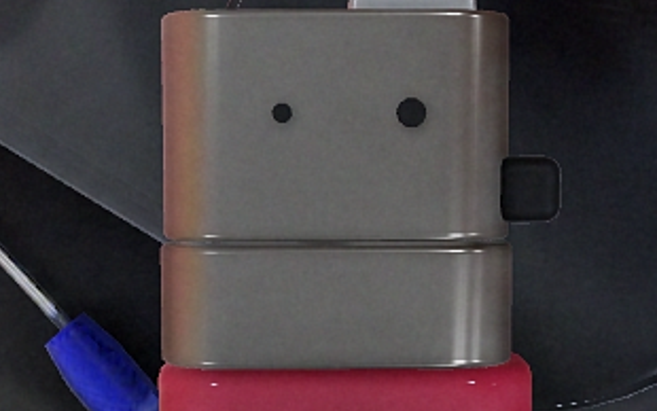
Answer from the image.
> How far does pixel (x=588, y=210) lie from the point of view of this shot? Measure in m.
0.131
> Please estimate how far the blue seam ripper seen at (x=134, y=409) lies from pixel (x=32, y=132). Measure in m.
0.038
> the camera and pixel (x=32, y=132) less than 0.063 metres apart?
No.
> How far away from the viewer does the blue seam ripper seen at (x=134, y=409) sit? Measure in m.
0.157
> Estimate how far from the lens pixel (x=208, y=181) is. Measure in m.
0.081
